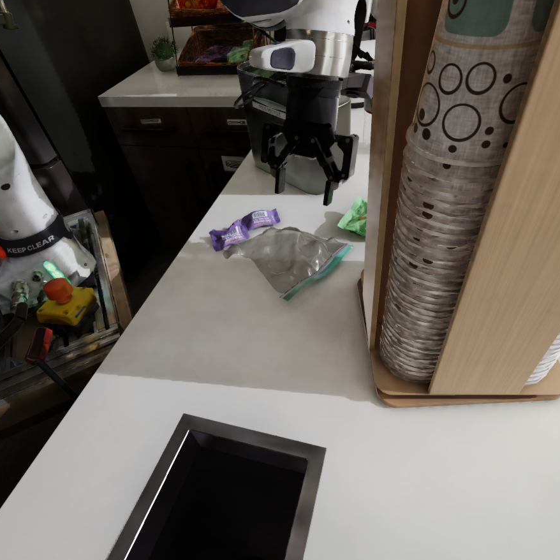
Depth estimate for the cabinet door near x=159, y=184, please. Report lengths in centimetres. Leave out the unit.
166
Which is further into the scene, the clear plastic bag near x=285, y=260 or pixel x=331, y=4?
clear plastic bag near x=285, y=260
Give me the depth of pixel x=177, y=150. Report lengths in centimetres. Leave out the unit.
150
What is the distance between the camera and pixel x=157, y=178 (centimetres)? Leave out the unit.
163
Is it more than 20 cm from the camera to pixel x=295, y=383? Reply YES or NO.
YES.
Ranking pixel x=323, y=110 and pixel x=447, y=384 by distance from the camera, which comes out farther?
pixel x=323, y=110
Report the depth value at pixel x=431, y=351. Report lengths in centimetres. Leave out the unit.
40
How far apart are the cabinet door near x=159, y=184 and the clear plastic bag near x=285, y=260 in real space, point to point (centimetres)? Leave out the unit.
122
